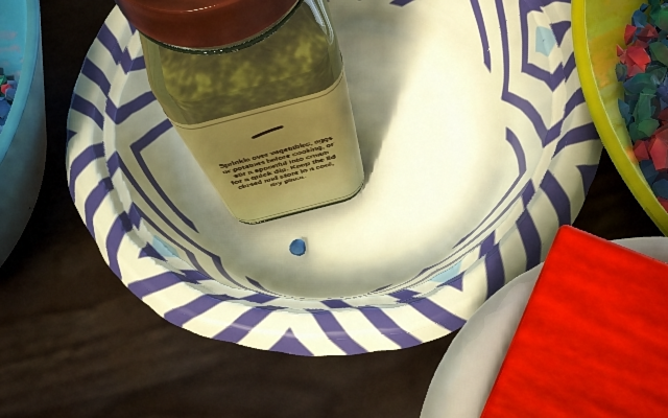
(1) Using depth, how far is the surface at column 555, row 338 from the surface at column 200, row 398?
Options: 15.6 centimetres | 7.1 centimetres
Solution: 15.6 centimetres
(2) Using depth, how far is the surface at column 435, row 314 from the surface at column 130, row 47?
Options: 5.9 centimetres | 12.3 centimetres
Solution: 12.3 centimetres
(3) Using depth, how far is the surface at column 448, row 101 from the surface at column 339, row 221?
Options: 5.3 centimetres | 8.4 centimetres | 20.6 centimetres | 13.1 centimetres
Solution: 5.3 centimetres
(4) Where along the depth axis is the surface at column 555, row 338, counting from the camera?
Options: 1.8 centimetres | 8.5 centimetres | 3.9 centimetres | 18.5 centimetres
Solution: 8.5 centimetres
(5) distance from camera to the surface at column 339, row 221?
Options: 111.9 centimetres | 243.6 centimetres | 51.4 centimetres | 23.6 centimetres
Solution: 23.6 centimetres
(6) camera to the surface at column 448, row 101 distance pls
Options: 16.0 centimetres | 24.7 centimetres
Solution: 24.7 centimetres
